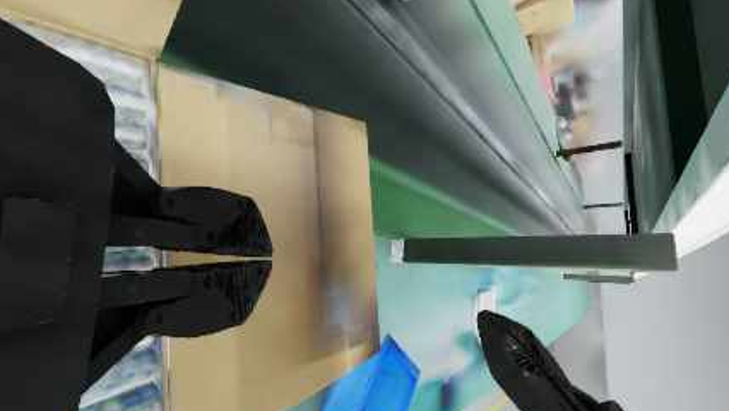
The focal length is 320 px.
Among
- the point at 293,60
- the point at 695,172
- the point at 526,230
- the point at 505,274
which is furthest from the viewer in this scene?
the point at 526,230

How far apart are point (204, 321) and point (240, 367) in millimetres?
111

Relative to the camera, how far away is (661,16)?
41.1 cm

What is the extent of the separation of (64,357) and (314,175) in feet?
0.719

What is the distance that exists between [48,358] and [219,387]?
0.553 ft

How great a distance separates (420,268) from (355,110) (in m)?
0.336

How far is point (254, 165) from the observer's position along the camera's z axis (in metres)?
0.233

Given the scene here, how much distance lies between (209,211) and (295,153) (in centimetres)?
14.2

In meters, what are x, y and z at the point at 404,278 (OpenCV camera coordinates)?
(0.079, 0.141, 0.608)

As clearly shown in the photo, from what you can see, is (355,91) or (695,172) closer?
(695,172)

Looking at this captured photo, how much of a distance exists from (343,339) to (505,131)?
1.263 meters

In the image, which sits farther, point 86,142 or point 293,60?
point 293,60

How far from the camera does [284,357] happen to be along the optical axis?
0.776ft

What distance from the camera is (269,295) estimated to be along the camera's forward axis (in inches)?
9.14

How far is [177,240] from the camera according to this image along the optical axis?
0.363 ft

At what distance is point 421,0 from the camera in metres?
0.792

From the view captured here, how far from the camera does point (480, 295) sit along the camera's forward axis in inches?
34.67

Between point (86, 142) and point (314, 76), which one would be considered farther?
point (314, 76)

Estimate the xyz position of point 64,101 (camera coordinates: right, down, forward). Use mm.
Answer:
(-57, -20, 65)

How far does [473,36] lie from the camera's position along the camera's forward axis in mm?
1072

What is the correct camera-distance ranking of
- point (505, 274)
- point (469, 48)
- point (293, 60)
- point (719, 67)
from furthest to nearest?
point (505, 274) → point (469, 48) → point (293, 60) → point (719, 67)

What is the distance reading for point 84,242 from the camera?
0.068m

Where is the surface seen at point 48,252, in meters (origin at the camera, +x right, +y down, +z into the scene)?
(-0.055, 0.008, 0.059)
